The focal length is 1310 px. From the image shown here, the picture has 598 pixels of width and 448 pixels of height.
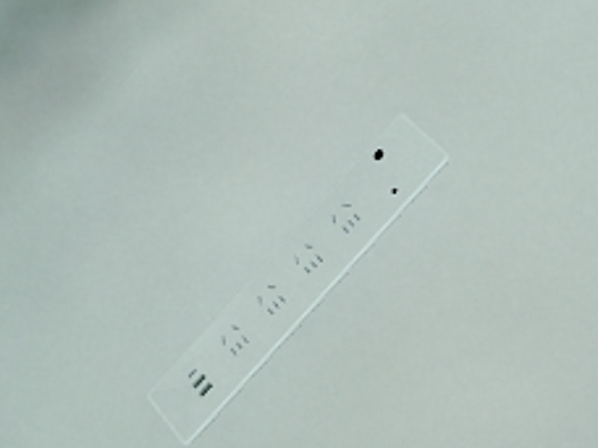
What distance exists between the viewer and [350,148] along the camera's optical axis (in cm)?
99.6

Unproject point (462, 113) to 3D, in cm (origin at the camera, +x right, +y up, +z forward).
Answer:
(12.0, 8.1, 95.8)

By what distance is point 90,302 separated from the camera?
3.508ft

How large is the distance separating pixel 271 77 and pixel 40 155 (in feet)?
0.763

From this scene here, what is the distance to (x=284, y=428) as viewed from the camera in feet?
3.103

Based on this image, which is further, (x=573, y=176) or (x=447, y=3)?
(x=447, y=3)

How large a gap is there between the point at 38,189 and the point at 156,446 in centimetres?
27.2

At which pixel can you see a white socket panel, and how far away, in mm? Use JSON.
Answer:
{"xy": [384, 182], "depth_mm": 968}

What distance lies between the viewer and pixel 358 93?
39.70 inches

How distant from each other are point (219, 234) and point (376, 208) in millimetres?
138

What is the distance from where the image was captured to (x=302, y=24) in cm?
105.6

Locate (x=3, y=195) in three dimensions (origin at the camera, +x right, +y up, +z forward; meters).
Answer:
(-0.260, 0.025, 1.155)

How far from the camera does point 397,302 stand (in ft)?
3.065

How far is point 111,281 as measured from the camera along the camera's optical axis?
106.6cm

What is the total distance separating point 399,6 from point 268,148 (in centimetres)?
15.0

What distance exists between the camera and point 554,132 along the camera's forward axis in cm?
91.8
